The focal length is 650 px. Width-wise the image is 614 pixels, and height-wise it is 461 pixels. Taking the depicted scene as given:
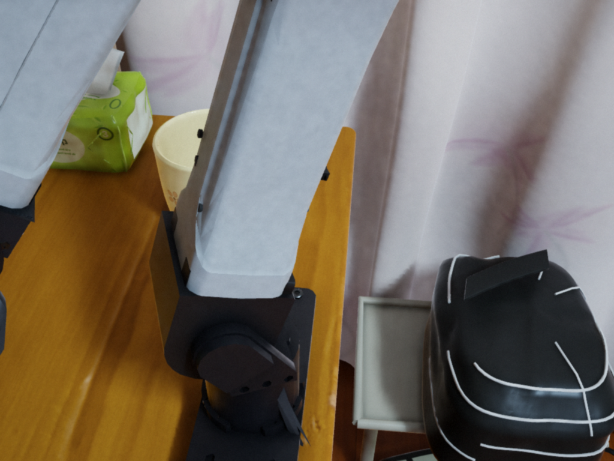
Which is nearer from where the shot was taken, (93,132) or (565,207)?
(93,132)

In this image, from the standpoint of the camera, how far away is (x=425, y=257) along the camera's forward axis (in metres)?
1.138

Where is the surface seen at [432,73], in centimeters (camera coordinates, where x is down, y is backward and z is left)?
(-18.2, -75.1, -14.5)

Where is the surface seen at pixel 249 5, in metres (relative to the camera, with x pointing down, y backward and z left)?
(-0.090, -0.259, 0.023)

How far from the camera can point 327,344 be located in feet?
1.667

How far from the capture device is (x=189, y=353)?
1.128 feet

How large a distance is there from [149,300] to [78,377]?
0.283ft

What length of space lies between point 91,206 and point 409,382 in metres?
0.575

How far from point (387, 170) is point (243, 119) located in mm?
657

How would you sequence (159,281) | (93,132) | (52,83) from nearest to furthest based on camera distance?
(52,83) → (159,281) → (93,132)

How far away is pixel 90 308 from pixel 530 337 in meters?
0.539

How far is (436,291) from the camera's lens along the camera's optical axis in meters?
0.929

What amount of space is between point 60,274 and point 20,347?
7.9cm

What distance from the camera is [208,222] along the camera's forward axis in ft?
0.987

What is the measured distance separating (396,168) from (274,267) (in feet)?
1.928

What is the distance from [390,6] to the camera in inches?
9.87

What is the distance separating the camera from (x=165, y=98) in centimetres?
81.2

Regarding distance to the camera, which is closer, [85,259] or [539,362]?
[85,259]

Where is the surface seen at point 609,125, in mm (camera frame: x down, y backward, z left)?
(-127, -777, -364)

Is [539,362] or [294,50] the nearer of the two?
[294,50]

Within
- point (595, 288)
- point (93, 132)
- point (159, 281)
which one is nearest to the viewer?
point (159, 281)

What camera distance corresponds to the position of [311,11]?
0.243 m

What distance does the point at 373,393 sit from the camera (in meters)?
0.974
